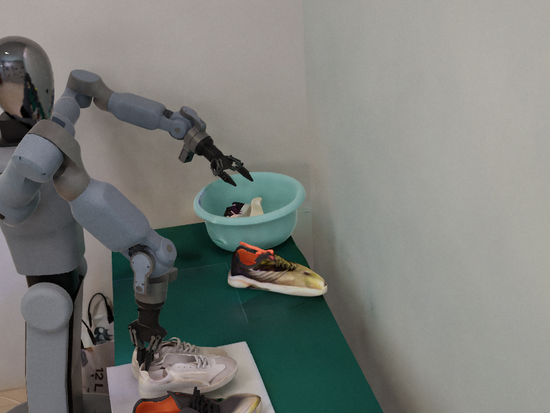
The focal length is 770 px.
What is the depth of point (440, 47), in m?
1.529
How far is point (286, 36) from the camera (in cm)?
266.8
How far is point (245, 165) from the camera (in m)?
2.855
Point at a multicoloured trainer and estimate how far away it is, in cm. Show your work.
Pixel: (274, 274)
Edge pixels: (231, 263), (326, 283)
Apparent span = sqrt((326 - 231)^2 + (283 - 263)^2) = 97 px
Physical span: about 28.5 cm
Distance from the camera = focal length * physical span / apparent span = 770 * 28.5 / 97 = 226.2 cm
